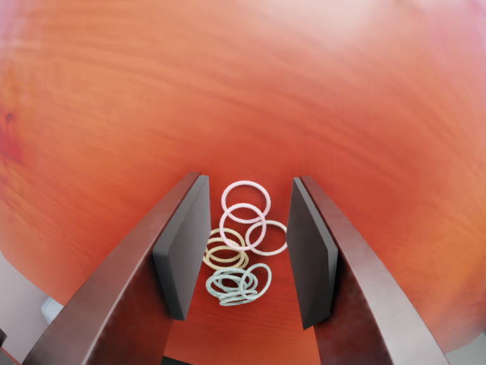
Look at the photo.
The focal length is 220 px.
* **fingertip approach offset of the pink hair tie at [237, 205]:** 0.011 m
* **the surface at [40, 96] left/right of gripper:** Left
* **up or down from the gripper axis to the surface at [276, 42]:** Up
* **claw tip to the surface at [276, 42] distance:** 0.062 m
